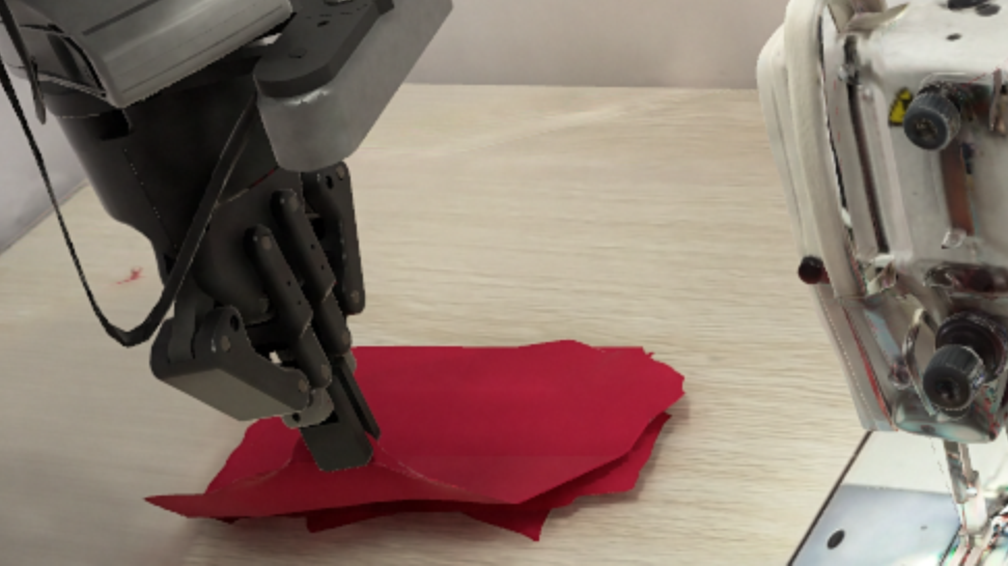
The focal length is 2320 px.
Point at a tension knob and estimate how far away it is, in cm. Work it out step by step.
Location: (942, 380)
Endpoints: (939, 406), (967, 348)
Size in pixels = √((967 − 939)² + (406 − 348)²) = 64 px
Real size ≈ 2.0 cm
Distance from the camera = focal length × real size / size in pixels = 2320 × 2.0 / 64 = 72.5 cm
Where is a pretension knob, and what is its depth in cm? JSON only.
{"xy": [934, 131], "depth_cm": 67.8}
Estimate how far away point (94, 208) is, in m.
1.243
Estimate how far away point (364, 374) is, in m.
1.022
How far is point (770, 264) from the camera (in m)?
1.043
